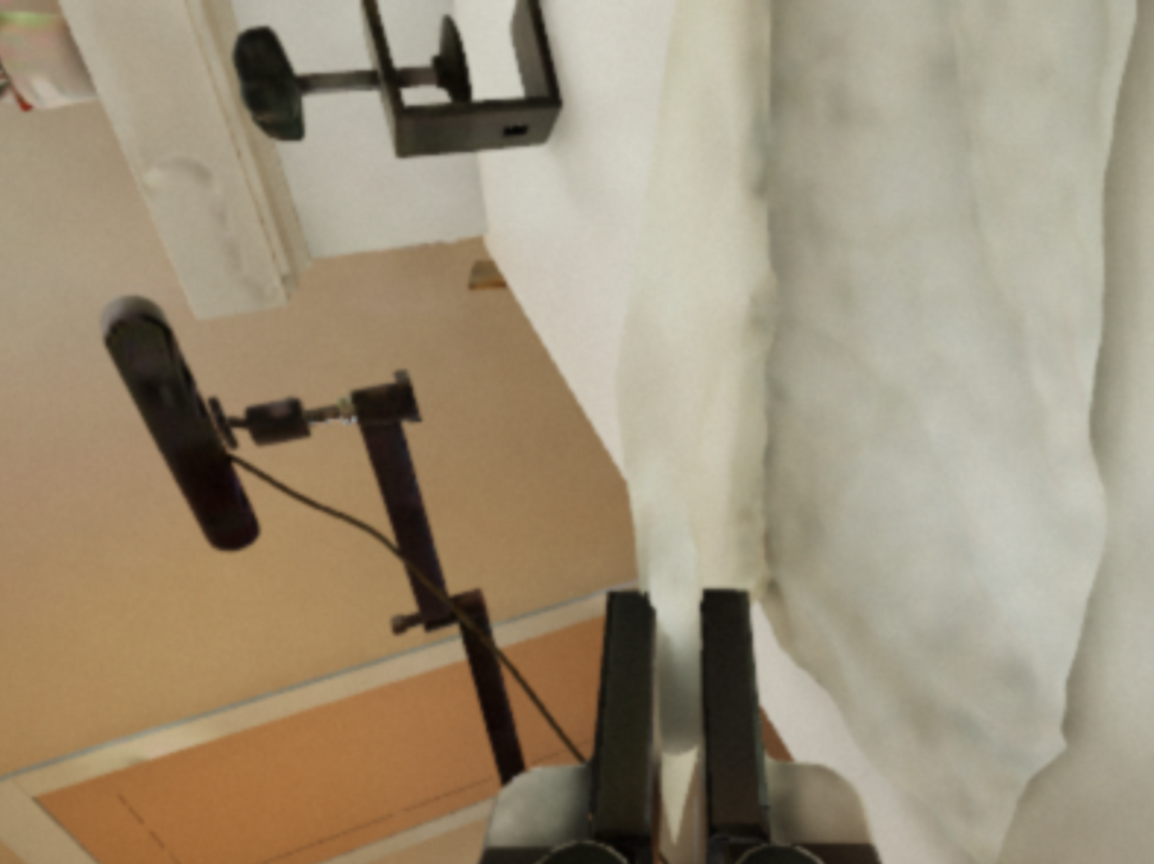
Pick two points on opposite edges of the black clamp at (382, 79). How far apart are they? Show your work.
Actual size: about 12.6 cm
Endpoints: (237, 79), (556, 79)
Apparent size = 556 - 237 = 319 px
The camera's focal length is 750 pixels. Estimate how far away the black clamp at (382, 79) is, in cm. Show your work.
Distance = focal length * actual size / apparent size = 750 * 12.6 / 319 = 29.6 cm
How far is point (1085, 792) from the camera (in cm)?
13.5
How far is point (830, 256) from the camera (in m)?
0.162
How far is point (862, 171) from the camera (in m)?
0.143
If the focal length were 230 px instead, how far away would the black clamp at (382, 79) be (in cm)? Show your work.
Distance = focal length * actual size / apparent size = 230 * 12.6 / 319 = 9.1 cm
